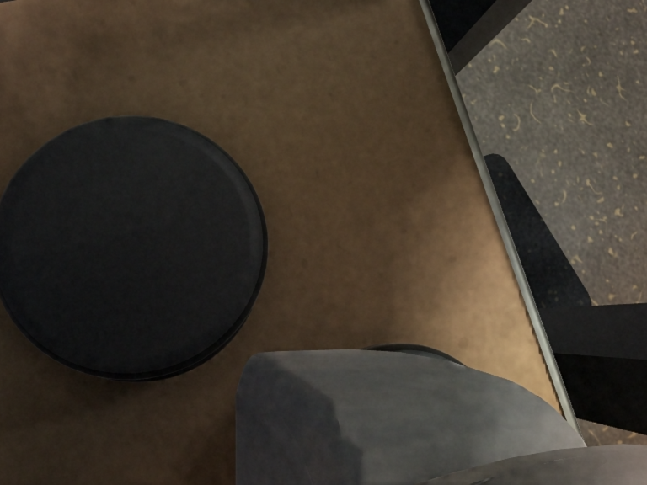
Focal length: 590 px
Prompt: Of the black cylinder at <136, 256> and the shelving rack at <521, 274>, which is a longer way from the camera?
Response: the shelving rack

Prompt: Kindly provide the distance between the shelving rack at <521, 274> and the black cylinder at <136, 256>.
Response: 14.9 cm

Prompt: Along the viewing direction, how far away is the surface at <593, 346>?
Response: 89.4 cm

